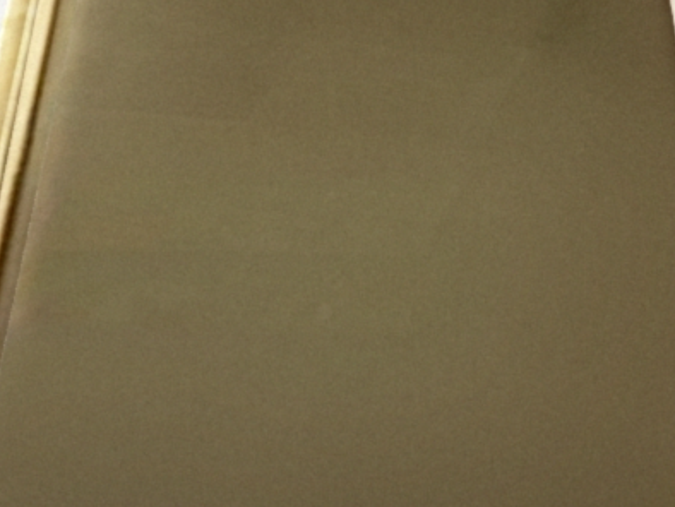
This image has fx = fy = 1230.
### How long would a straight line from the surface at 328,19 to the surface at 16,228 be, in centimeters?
Just about 4.2cm.

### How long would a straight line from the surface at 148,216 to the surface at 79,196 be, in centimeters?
Just about 0.8cm.

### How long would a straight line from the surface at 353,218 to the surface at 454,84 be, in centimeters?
Just about 2.2cm.

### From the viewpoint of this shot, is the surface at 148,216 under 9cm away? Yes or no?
no

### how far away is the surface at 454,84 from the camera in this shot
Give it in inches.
5.4in, roughly.

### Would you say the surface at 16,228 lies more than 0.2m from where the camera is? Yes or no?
no

